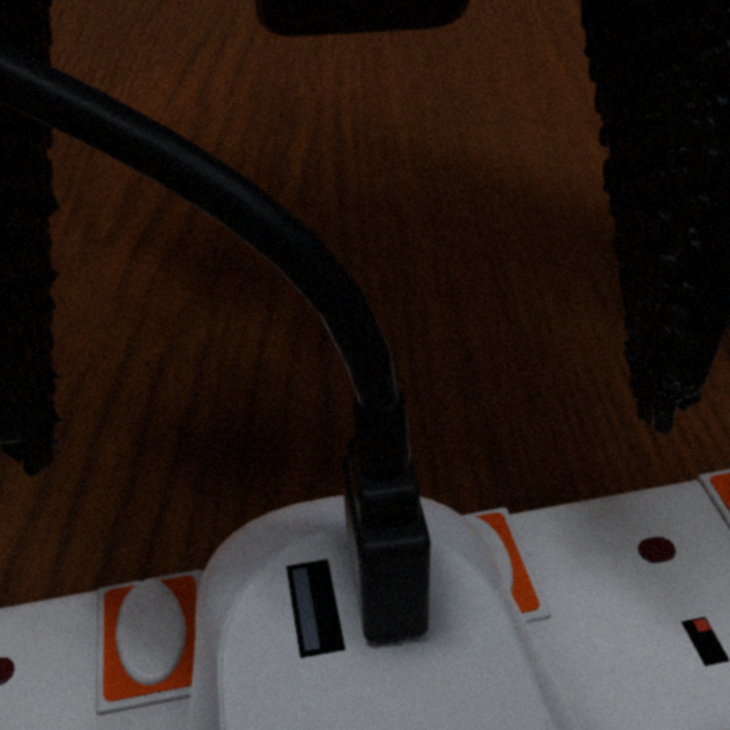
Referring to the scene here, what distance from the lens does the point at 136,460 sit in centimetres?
20.4

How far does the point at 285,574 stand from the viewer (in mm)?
107

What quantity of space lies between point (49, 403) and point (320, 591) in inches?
1.61

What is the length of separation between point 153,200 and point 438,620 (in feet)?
0.710

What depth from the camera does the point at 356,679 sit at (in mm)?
97

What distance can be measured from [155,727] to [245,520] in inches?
2.46

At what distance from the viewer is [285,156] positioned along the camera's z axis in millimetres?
306

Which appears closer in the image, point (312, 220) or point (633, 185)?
point (633, 185)

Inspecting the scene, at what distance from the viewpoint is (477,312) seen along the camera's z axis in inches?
9.43

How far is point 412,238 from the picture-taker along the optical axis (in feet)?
0.874

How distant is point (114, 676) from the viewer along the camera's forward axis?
13.6cm

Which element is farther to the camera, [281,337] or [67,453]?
[281,337]

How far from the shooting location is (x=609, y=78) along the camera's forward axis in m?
0.120

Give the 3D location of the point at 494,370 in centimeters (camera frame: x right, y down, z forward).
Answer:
(3.2, 0.1, 22.2)

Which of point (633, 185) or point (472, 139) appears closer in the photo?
point (633, 185)

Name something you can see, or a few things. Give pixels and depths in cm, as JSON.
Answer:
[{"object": "black usb charging cable", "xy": [260, 212], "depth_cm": 7.1}]

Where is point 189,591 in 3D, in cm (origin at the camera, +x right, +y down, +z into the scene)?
(-2.9, 3.7, 14.7)

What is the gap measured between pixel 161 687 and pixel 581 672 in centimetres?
6.3
